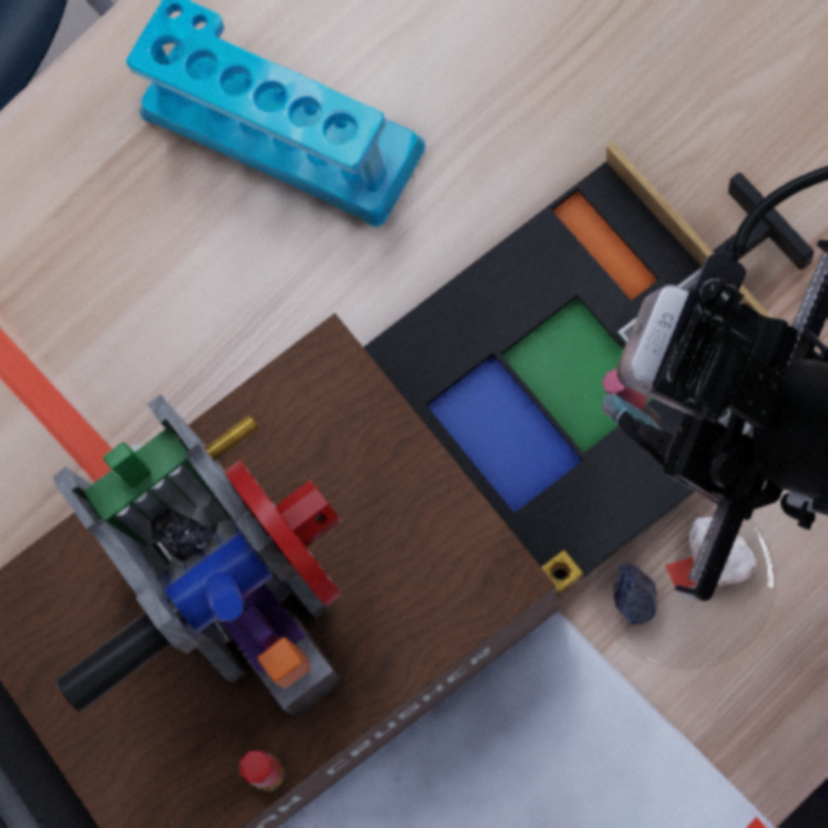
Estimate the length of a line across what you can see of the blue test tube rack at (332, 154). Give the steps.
True size ≈ 17.0 cm
Edge pixels: (136, 42), (403, 188)
Size in pixels = sqrt((403 - 136)^2 + (188 - 42)^2) = 304 px
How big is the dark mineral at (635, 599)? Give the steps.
True size ≈ 3.0 cm
Edge pixels: (635, 566), (635, 623)
Size in pixels = 623 - 566 = 57 px
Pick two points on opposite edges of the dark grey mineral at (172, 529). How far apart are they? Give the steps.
True size ≈ 2.9 cm
Edge pixels: (154, 517), (203, 550)
Size in pixels = sqrt((203 - 154)^2 + (550 - 517)^2) = 59 px
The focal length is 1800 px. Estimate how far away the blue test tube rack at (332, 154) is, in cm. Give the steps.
Distance = focal length * true size / size in pixels = 1800 * 17.0 / 304 = 100.7 cm
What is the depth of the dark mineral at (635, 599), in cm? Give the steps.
Distance = focal length * true size / size in pixels = 1800 * 3.0 / 57 = 94.7 cm
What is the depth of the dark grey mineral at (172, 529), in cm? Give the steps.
Distance = focal length * true size / size in pixels = 1800 * 2.9 / 59 = 88.5 cm
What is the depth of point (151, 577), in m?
0.82
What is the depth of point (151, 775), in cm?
88.6
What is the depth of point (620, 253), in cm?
98.2
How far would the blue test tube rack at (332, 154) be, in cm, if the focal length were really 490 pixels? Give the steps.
Distance = focal length * true size / size in pixels = 490 * 17.0 / 304 = 27.4 cm
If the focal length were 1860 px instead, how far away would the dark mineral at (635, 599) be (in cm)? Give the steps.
Distance = focal length * true size / size in pixels = 1860 * 3.0 / 57 = 97.9 cm
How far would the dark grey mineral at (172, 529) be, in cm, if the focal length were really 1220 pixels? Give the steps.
Distance = focal length * true size / size in pixels = 1220 * 2.9 / 59 = 60.0 cm
